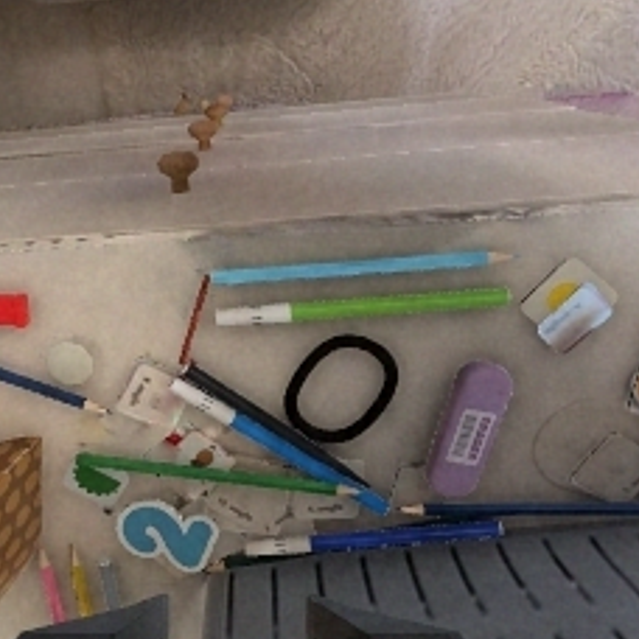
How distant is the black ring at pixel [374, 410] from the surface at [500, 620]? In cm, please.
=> 12.6 cm
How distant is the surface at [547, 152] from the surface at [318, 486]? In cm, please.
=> 30.0 cm
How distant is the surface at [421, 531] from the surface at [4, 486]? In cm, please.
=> 24.5 cm
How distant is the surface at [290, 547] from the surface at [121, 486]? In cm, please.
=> 11.0 cm
